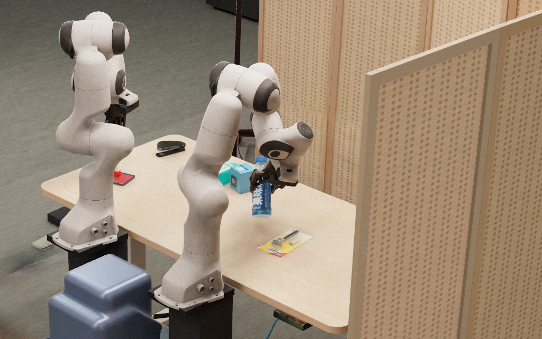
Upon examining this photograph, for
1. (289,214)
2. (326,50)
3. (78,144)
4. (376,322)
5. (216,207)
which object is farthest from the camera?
(326,50)

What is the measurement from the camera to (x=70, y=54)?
4.079m

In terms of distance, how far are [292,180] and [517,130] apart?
94.8cm

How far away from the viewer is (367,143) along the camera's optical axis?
118.91 inches

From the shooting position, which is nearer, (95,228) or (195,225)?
(195,225)

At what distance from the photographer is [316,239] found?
4361 millimetres

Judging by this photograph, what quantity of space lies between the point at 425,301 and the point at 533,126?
577 millimetres

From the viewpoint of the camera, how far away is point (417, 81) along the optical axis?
3112mm

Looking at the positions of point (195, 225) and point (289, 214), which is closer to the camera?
point (195, 225)

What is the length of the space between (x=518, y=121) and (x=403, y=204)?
499 mm

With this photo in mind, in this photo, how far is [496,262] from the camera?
12.090ft

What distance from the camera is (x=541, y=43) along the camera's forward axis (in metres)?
3.484

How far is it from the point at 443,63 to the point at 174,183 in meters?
1.756

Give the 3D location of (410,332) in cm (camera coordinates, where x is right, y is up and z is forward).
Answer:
(37.0, -43.1, 345.8)

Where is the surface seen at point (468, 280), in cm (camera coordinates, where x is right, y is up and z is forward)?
(54.2, -30.4, 358.3)

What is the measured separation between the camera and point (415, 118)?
10.354 feet

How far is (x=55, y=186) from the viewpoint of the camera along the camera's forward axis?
4663mm
